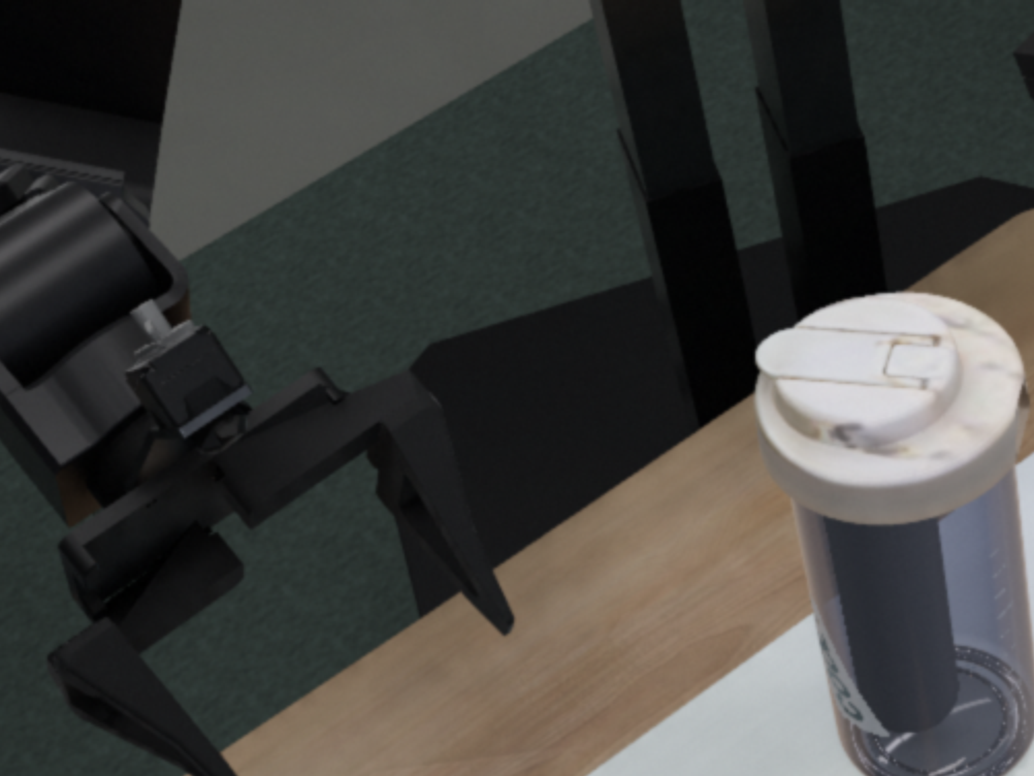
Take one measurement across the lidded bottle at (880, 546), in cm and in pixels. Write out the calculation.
Physical span ~ 7.0 cm
Edges: (801, 549), (1023, 542)
Span in the image = sqrt((1023 - 801)**2 + (549 - 542)**2) = 222 px
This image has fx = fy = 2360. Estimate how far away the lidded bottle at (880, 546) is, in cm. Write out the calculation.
Depth = focal length * physical span / span in the image = 2360 * 7.0 / 222 = 74.4 cm
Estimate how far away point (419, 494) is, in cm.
77.4
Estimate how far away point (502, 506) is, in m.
1.812
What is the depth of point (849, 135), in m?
1.483
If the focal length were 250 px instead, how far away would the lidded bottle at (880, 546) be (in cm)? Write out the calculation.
Depth = focal length * physical span / span in the image = 250 * 7.0 / 222 = 7.9 cm
